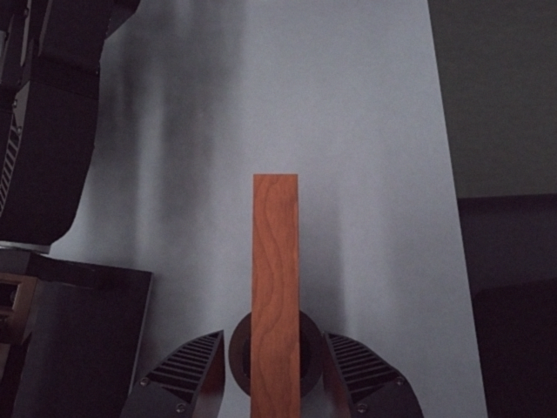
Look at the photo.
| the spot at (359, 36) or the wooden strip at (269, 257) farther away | The spot at (359, 36). |
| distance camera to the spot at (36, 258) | 20.6 cm. |
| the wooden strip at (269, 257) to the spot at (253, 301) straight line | 2.0 cm. |
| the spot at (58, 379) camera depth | 27.5 cm. |
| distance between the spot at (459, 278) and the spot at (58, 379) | 24.6 cm. |
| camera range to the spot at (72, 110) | 19.4 cm. |
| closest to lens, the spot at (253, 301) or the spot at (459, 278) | The spot at (253, 301). |
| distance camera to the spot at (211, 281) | 29.5 cm. |
